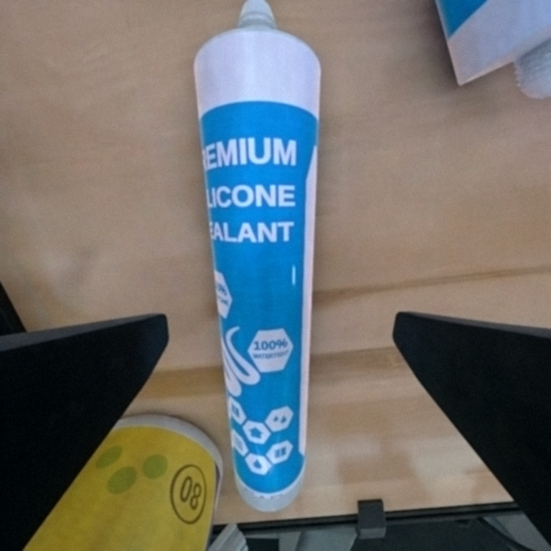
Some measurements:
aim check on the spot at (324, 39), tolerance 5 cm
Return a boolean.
False

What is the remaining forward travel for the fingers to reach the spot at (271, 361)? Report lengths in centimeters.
The spot at (271, 361) lies ahead of the gripper tips, along the gripper axis, by 1.6 cm.

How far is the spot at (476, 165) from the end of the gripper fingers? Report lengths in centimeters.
Measured at the fingertips, my distance to the spot at (476, 165) is 13.7 cm.

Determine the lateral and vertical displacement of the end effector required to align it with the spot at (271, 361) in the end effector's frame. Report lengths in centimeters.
Aligning the claw with the spot at (271, 361) in the end effector's frame takes 0.4 cm left and 2.9 cm down.

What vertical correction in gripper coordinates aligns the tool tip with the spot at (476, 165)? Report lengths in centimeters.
The gripper's vertical error to the spot at (476, 165), expressed in its own frame, is 5.9 cm up.

